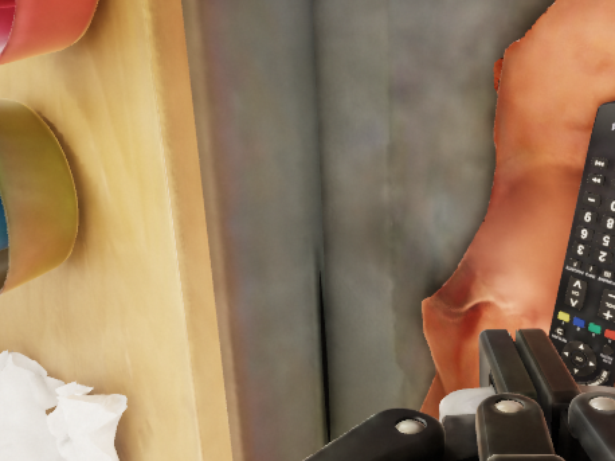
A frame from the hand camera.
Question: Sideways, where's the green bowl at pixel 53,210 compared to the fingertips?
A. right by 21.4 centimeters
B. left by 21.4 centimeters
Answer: B

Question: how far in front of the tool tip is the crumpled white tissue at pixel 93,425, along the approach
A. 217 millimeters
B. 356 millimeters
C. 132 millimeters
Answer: A

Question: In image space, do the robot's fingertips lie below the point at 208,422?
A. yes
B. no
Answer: B

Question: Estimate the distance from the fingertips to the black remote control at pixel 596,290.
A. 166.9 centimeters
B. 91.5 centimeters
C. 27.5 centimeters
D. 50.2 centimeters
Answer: C

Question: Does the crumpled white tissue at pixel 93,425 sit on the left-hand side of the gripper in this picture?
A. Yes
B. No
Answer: A

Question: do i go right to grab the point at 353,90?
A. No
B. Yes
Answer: A

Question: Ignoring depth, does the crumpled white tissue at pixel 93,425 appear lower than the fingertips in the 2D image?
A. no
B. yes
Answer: B

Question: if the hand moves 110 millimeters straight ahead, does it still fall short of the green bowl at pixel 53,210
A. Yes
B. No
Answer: A

